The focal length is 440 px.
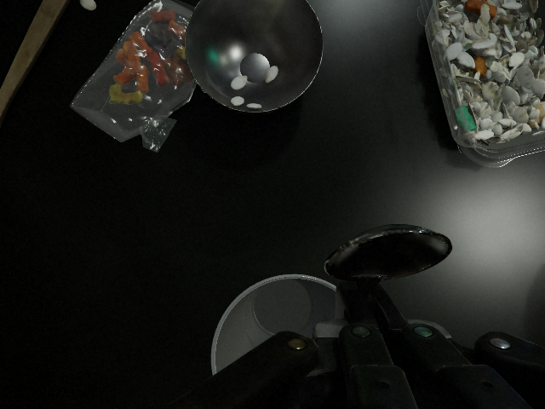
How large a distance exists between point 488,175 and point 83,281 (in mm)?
417

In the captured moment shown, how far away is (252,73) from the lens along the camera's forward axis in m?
0.442

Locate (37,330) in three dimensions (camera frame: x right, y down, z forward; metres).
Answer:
(-0.228, 0.122, 0.428)

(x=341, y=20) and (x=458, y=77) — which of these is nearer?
(x=458, y=77)

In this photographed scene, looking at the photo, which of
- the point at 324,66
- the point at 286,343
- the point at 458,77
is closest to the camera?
the point at 286,343

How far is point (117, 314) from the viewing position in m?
0.430

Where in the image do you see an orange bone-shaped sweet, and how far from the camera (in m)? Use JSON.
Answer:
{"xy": [470, 4], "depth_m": 0.419}

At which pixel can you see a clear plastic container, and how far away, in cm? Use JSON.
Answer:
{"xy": [444, 72], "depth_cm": 38.7}

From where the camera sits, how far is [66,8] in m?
0.443

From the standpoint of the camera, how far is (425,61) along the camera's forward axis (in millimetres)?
450

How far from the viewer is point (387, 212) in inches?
17.40

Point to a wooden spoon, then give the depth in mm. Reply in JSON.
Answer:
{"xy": [36, 30], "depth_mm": 432}

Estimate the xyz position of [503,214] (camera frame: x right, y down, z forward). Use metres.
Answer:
(0.233, 0.010, 0.445)

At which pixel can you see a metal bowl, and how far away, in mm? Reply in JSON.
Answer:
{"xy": [214, 30], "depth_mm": 421}

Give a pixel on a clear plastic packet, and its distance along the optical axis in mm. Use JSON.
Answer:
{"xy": [146, 70], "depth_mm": 416}

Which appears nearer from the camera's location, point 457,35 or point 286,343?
point 286,343

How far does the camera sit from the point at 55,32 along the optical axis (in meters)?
0.441

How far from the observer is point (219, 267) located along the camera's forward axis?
43.5 cm

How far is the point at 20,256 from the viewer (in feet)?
1.412

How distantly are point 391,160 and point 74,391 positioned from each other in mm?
384

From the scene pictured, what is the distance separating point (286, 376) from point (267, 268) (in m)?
0.331

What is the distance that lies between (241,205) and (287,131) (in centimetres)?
8.8

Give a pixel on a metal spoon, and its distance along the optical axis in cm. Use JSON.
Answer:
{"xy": [367, 250], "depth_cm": 13.9}
